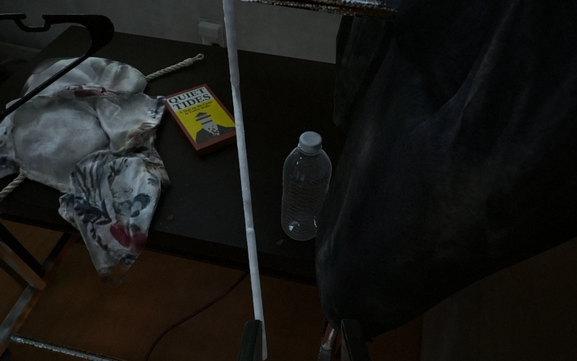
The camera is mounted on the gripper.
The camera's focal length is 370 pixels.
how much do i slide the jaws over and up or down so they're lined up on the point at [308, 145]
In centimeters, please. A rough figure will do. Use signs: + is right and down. (2, -4)
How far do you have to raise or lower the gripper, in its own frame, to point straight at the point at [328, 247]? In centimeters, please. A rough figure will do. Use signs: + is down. 6
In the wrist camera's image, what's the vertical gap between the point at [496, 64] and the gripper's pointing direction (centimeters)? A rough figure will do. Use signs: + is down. -10
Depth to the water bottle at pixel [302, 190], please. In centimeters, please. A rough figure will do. 50
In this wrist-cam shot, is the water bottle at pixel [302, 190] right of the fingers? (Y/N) Y
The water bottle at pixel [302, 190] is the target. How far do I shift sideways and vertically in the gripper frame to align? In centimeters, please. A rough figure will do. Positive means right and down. (1, 3)
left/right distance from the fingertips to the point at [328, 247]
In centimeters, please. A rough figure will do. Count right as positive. 4
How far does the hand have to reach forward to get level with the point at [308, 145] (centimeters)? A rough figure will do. 33
